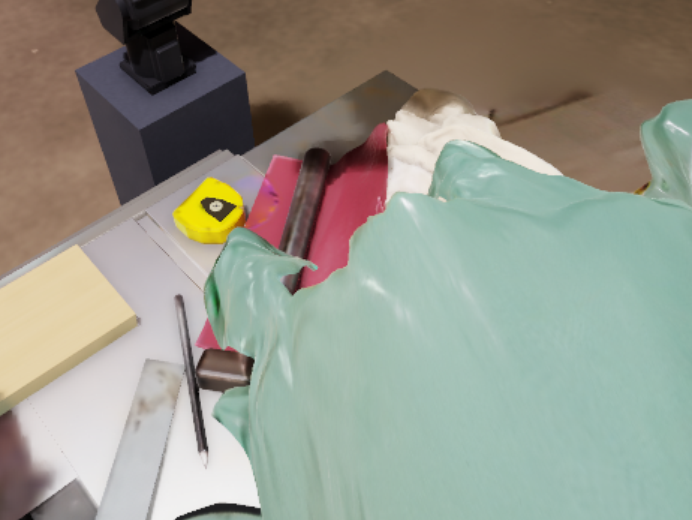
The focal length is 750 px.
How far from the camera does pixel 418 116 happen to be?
0.713 metres

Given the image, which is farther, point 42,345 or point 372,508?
point 42,345

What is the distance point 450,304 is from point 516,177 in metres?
0.096

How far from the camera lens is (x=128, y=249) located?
0.659 metres

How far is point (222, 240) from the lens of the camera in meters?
0.657

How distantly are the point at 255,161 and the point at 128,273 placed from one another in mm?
173

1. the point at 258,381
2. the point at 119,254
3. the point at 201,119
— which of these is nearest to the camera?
the point at 258,381

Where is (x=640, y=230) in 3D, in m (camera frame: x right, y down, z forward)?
(0.136, -0.014, 0.356)

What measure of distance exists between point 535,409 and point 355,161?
40.5 cm

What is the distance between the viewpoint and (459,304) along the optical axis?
31.4 cm

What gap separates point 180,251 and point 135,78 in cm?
24.8

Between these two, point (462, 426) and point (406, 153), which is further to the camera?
point (406, 153)

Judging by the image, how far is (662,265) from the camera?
34.8 centimetres

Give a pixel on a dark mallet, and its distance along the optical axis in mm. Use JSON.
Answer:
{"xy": [304, 191], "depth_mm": 668}

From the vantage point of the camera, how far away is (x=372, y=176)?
2.081ft

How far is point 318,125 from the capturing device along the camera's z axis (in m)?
0.762

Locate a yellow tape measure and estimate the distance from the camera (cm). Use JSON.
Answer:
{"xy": [217, 203], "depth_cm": 66.3}

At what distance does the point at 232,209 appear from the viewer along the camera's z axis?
25.97 inches

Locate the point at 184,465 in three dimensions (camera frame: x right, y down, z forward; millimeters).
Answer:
(-116, 147, 534)
